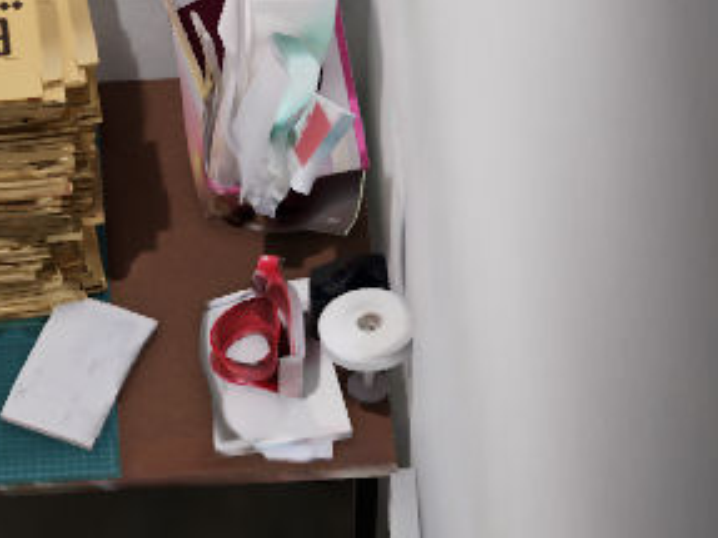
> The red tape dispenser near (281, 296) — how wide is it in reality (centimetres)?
10 cm
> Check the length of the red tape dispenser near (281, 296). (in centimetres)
15 cm
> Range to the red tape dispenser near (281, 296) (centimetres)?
450 cm
